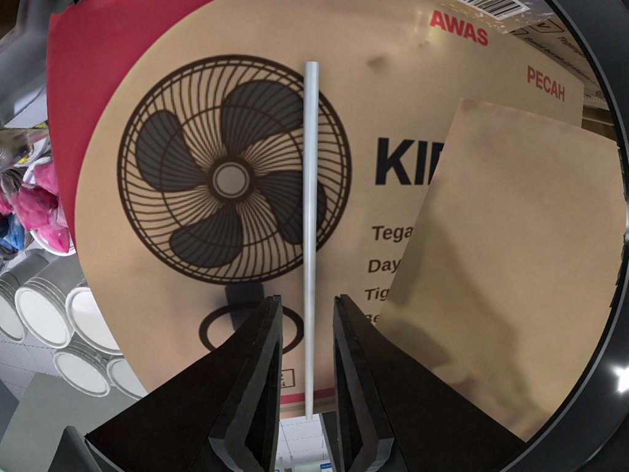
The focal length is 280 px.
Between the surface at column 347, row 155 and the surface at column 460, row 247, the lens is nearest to the surface at column 460, row 247.
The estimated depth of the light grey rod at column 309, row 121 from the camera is 4.9 in.
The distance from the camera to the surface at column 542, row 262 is 2.8 in.
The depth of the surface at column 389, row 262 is 7.1 in.
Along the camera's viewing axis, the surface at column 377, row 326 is 4.5 in out.
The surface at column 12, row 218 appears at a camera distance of 18.3 in.
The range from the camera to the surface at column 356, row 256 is 6.8 in.
